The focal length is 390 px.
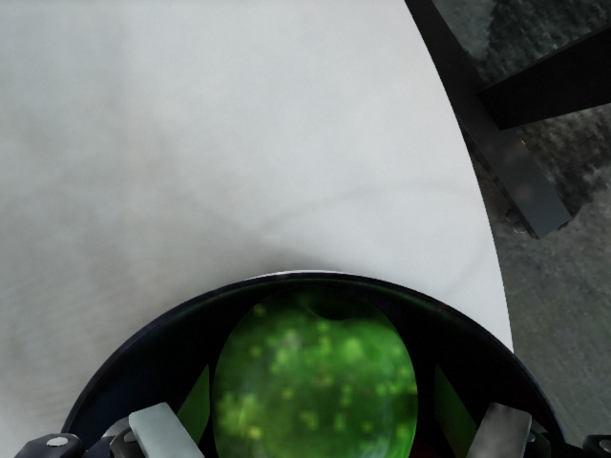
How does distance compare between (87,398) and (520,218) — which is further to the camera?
(520,218)

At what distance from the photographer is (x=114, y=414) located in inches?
5.77

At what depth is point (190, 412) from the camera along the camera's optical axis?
0.122 m

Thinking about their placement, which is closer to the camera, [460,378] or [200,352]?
[460,378]

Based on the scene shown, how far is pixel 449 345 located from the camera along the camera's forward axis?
161 mm

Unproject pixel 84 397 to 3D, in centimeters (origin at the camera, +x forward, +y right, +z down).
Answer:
(11.8, -6.8, 5.2)

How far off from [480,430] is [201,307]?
0.334 ft

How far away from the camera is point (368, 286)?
6.09 inches

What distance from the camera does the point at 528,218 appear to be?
826 millimetres

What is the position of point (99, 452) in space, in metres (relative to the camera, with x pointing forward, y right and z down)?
(0.099, -0.053, 0.057)

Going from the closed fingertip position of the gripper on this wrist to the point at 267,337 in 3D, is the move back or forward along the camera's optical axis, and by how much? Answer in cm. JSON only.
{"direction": "back", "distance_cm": 3.5}

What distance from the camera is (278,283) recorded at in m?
0.159

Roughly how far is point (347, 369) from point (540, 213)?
0.864 m

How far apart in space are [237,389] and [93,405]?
0.165ft

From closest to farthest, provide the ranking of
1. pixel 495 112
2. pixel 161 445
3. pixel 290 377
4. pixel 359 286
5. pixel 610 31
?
1. pixel 161 445
2. pixel 290 377
3. pixel 359 286
4. pixel 610 31
5. pixel 495 112

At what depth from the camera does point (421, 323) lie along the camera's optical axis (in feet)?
0.538

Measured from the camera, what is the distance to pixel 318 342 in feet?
0.384

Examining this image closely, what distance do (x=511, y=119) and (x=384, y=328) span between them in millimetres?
750

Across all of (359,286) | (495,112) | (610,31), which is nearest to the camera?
(359,286)

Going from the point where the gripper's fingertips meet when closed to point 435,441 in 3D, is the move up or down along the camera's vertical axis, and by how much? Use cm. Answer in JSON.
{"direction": "down", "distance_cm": 4.2}

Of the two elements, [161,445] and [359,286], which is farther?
[359,286]

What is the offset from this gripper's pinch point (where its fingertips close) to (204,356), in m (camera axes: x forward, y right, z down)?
(0.021, -0.052, 0.001)

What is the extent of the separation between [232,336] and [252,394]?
26 mm

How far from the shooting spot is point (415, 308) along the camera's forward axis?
15.5 centimetres

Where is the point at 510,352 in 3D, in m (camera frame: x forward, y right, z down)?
(0.118, 0.062, 0.038)

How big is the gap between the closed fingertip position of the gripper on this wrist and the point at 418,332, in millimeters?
48

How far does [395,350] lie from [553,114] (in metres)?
0.662
